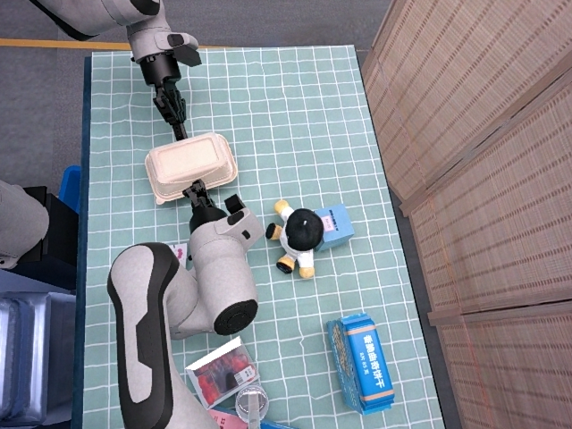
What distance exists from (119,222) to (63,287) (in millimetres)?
475

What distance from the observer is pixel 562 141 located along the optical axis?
885 millimetres

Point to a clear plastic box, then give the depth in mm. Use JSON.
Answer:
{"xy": [225, 374], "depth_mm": 688}

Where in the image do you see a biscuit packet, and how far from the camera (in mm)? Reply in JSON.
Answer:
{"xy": [372, 366], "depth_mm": 631}

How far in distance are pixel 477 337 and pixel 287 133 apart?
3.125ft

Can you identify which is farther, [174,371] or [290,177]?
[290,177]

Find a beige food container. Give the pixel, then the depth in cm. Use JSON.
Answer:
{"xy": [170, 176], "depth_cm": 77.1}

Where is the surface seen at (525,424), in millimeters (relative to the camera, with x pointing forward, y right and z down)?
(1104, 696, 608)

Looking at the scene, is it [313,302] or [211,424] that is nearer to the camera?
[211,424]

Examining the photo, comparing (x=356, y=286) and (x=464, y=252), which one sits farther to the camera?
(x=464, y=252)

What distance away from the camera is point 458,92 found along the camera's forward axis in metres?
1.137

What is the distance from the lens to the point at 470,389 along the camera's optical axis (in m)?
1.363

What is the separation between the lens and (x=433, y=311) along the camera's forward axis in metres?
1.557

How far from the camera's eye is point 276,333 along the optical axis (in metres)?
0.798

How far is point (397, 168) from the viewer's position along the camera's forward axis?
5.304 feet

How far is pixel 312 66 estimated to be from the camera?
3.378 ft

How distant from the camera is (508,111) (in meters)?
1.029

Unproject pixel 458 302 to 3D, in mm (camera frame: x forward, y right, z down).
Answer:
(1372, 624, 317)

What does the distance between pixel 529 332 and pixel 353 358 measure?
69.6 cm

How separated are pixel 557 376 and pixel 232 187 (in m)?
0.951
